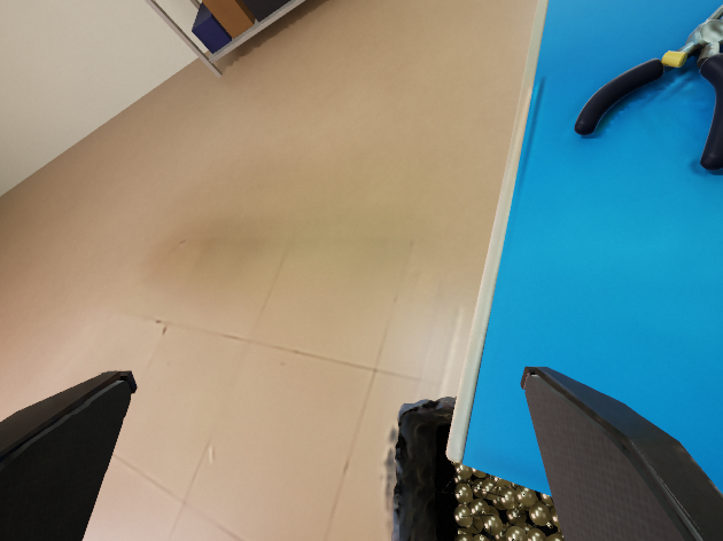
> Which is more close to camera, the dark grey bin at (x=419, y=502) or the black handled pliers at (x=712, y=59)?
the black handled pliers
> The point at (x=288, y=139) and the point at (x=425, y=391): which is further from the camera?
the point at (x=288, y=139)
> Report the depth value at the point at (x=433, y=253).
46.6 in
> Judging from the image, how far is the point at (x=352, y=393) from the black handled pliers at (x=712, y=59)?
40.0 in
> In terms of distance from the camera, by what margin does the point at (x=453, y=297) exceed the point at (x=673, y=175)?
33.6 in
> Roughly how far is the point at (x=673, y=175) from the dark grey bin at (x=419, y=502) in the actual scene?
25.0 in
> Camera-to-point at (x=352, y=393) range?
43.8 in
